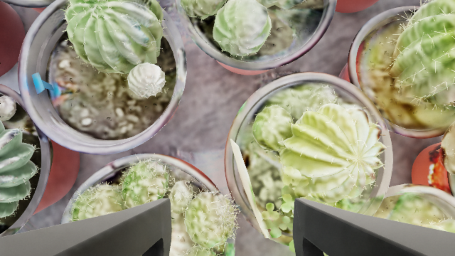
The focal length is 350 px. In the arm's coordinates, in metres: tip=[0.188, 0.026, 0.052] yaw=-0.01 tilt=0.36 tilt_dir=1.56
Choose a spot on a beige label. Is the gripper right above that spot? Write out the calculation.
Beige label: pixel (242, 169)
Where the gripper would land: (230, 186)
Offset right in the image: about 0.008 m
Offset up in the image: about 0.012 m
Image right, in the arm's axes = (cos(yaw), sin(yaw)) = (cos(-0.01), sin(-0.01)) = (1.000, -0.010)
Image up, in the arm's axes = (-sin(yaw), cos(yaw)) = (0.010, 1.000)
Move = offset right * image right + offset up * image up = 0.008 * (1.000, -0.010) + 0.012 * (0.010, 1.000) = (0.008, 0.012) m
New position = tip + move = (0.188, 0.026) + (0.008, 0.012) = (0.196, 0.038) m
Length of the move = sqrt(0.008^2 + 0.012^2) = 0.014 m
Lined up (within 0.02 m)? 0.014 < 0.02, so yes
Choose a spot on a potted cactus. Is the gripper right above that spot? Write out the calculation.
Potted cactus: pixel (75, 60)
Where the gripper would land: (230, 186)
Offset right in the image: about -0.116 m
Offset up in the image: about 0.093 m
Image right, in the arm's axes = (cos(yaw), sin(yaw)) = (cos(-0.01), sin(-0.01)) = (1.000, -0.010)
Image up, in the arm's axes = (-sin(yaw), cos(yaw)) = (0.010, 1.000)
Move = offset right * image right + offset up * image up = -0.116 * (1.000, -0.010) + 0.093 * (0.010, 1.000) = (-0.115, 0.094) m
New position = tip + move = (0.188, 0.026) + (-0.115, 0.094) = (0.073, 0.120) m
Length of the move = sqrt((-0.115)^2 + 0.094^2) = 0.149 m
Lined up (within 0.02 m)? 0.149 >= 0.02, so no
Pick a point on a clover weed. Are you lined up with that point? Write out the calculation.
Clover weed: pixel (288, 195)
Where the gripper would land: (230, 186)
Offset right in the image: about 0.032 m
Offset up in the image: about -0.001 m
Image right, in the arm's axes = (cos(yaw), sin(yaw)) = (cos(-0.01), sin(-0.01)) = (1.000, -0.010)
Image up, in the arm's axes = (-sin(yaw), cos(yaw)) = (0.010, 1.000)
Move = offset right * image right + offset up * image up = 0.032 * (1.000, -0.010) + (-0.001) * (0.010, 1.000) = (0.032, -0.001) m
New position = tip + move = (0.188, 0.026) + (0.032, -0.001) = (0.220, 0.025) m
Length of the move = sqrt(0.032^2 + (-0.001)^2) = 0.032 m
Lined up (within 0.02 m)? 0.032 >= 0.02, so no
